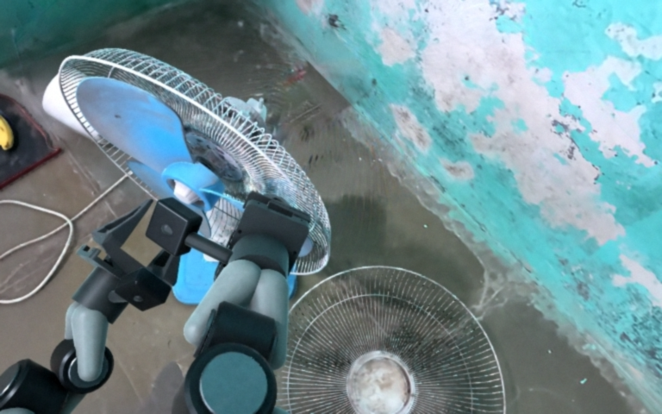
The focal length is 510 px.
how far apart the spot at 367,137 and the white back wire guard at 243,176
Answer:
around 54.0 centimeters
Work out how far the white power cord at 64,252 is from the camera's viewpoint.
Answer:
around 93.9 centimeters
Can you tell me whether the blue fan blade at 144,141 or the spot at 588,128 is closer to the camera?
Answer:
the blue fan blade at 144,141
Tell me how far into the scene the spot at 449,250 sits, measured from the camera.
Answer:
around 107.3 centimeters
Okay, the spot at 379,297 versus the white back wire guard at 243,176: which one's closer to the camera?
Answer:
the white back wire guard at 243,176
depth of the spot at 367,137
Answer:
around 118.5 centimeters
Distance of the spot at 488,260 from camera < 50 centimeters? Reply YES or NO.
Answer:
NO
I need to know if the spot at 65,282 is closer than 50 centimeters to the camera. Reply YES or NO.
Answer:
NO
